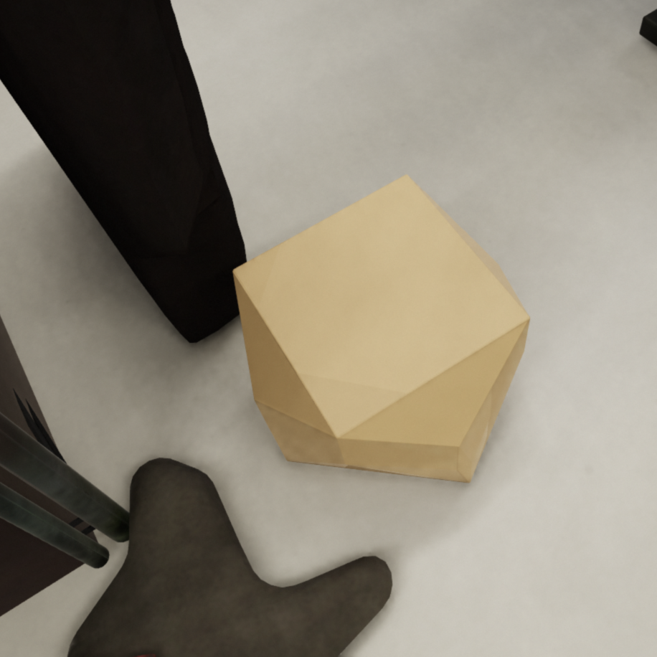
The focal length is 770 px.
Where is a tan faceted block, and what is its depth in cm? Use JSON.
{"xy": [422, 336], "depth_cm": 59.0}
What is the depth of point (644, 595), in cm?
64.2
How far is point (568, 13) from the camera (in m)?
1.024
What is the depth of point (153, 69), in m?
0.426
